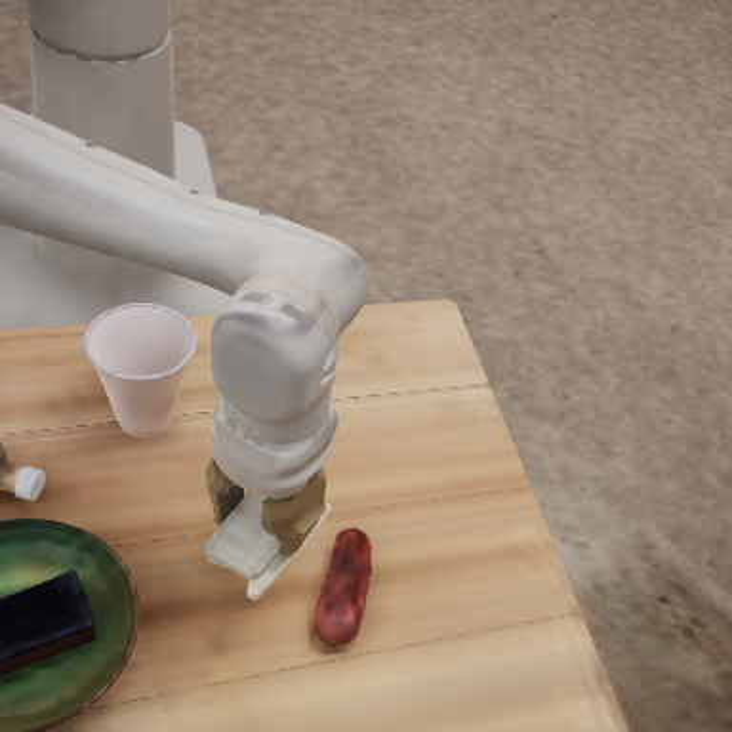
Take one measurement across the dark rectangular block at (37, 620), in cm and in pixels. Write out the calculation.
Real size ≈ 6.2 cm
Edges: (25, 589), (51, 656)
Apparent size = √((51 − 25)² + (656 − 589)²) = 72 px
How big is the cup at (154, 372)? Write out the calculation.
Real size ≈ 11.9 cm
Edges: (123, 305), (173, 411)
Apparent size = √((173 − 123)² + (411 − 305)²) = 117 px
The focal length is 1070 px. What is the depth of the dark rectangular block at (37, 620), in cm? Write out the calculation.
Distance = focal length × real size / apparent size = 1070 × 6.2 / 72 = 92.1 cm
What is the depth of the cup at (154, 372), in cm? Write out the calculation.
Distance = focal length × real size / apparent size = 1070 × 11.9 / 117 = 108.8 cm
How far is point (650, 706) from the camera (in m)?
1.521
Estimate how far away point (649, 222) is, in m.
2.326
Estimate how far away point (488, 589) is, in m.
1.066
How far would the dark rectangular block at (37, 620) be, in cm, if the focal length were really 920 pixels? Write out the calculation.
Distance = focal length × real size / apparent size = 920 × 6.2 / 72 = 79.2 cm
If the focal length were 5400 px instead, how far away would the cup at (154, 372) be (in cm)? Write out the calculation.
Distance = focal length × real size / apparent size = 5400 × 11.9 / 117 = 549.2 cm
